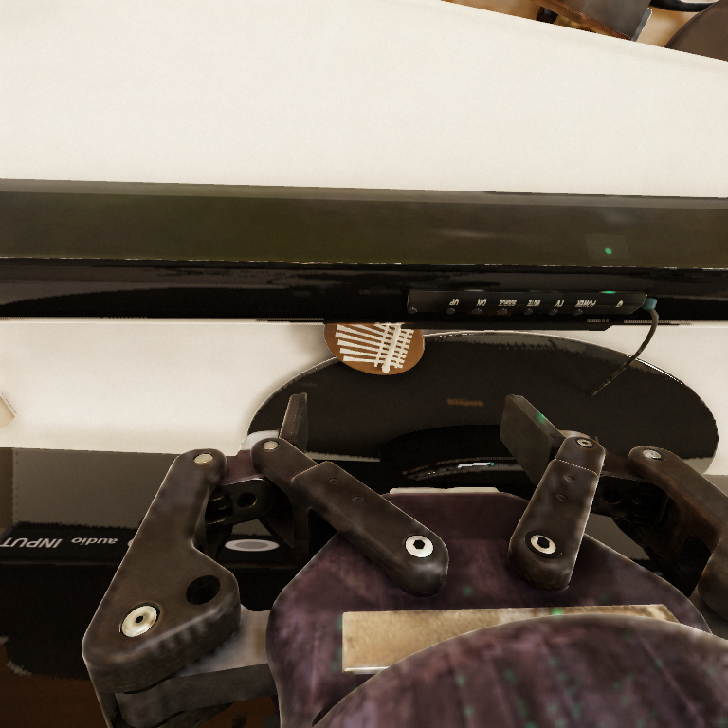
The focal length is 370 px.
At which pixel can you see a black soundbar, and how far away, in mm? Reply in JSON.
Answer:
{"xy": [430, 238], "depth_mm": 179}

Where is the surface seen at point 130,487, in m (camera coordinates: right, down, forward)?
(-0.145, 0.077, 0.233)

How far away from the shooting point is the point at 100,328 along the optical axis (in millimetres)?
264

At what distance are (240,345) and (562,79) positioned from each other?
0.260 m

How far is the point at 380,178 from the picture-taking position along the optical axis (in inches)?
9.11

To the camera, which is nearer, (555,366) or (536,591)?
(536,591)

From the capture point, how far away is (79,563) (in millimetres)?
186

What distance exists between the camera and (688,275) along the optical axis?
0.184 meters

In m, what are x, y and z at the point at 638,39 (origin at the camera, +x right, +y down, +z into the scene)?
(0.525, -0.622, 0.716)

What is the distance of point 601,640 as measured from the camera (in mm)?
39

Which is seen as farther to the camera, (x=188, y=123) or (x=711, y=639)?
(x=188, y=123)

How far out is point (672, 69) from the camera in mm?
214

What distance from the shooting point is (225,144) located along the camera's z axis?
22.0 cm

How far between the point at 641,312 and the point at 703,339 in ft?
0.516

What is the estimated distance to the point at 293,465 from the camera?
0.341 feet

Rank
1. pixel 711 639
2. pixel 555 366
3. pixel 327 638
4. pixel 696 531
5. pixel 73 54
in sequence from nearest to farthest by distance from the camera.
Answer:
1. pixel 711 639
2. pixel 327 638
3. pixel 696 531
4. pixel 73 54
5. pixel 555 366

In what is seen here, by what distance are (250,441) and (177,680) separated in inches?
2.68

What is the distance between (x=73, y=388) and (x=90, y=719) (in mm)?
221
